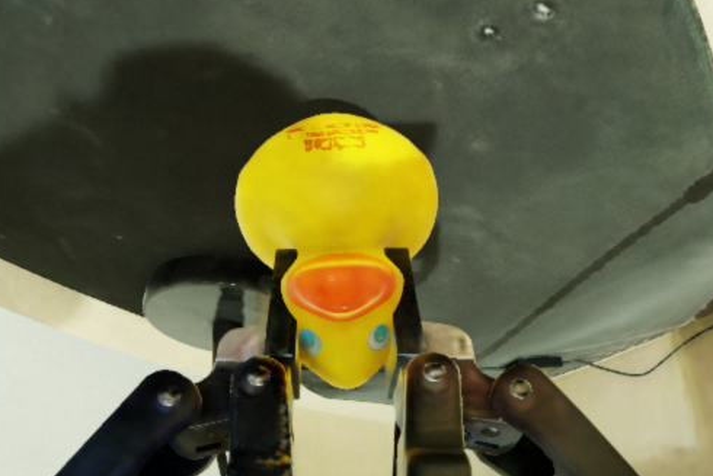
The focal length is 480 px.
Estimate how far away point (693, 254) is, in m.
0.250
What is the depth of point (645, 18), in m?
0.150
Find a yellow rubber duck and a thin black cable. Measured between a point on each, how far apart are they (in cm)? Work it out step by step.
Yellow rubber duck: at (347, 173), depth ~ 11.8 cm
Thin black cable: at (553, 361), depth ~ 38.5 cm
Difference in the image plane ~ 24.9 cm
Depth difference = 38.5 - 11.8 = 26.7 cm
Total distance = sqrt(difference in the image plane**2 + depth difference**2) = sqrt(24.9**2 + 26.7**2) = 36.5 cm
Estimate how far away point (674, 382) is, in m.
0.368
